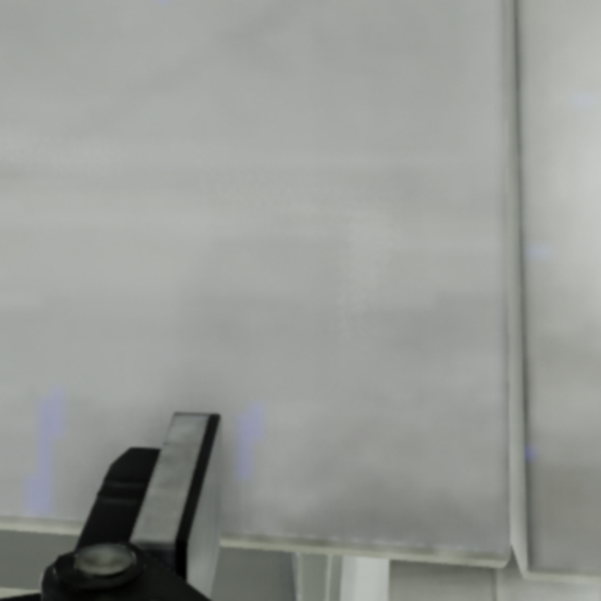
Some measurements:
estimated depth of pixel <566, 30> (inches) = 8.5
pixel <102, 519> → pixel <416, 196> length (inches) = 3.6
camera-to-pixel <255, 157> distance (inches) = 7.8
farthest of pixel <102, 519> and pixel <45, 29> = pixel <45, 29>
